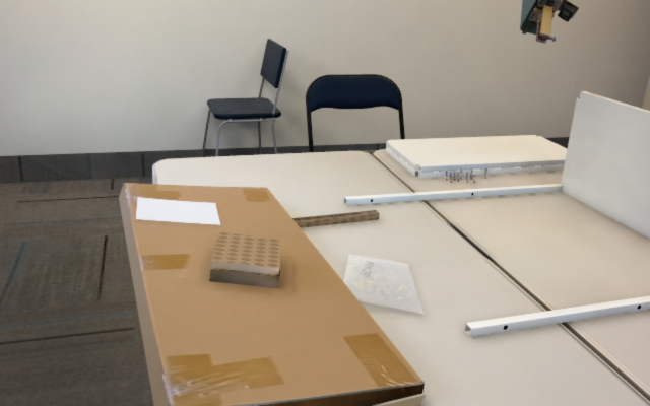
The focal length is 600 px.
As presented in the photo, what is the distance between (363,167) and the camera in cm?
159.3

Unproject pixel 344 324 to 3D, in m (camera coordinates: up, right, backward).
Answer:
(-0.166, 0.027, -0.821)

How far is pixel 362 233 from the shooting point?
120.4cm

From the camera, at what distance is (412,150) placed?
165.7 centimetres

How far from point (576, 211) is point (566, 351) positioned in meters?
0.587

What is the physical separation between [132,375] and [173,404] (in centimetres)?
140.3

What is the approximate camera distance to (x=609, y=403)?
2.490 ft

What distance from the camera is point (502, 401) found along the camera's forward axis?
2.474 ft

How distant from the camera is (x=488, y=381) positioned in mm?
790

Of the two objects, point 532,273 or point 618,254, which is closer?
point 532,273

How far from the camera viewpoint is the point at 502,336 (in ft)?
2.912

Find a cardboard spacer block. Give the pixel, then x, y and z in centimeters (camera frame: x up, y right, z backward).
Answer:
[271,282], at (-11.7, -7.8, -88.0)

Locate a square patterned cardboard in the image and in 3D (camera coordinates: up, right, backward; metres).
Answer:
[268, 260], at (-0.085, -0.084, -0.893)

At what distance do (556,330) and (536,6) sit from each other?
1.959ft

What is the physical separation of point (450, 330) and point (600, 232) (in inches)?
21.52

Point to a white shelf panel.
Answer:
(455, 149)

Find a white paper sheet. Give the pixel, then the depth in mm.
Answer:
[181,208], 1118 mm

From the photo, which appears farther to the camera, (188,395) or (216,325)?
(216,325)

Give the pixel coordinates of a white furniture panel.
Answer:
(622, 174)

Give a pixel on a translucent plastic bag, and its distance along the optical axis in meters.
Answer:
[403, 294], 0.954 meters

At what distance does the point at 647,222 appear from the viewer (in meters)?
1.239

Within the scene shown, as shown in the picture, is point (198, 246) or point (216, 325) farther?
point (198, 246)

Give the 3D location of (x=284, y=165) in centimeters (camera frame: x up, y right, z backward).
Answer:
(9.8, -10.6, -158.2)
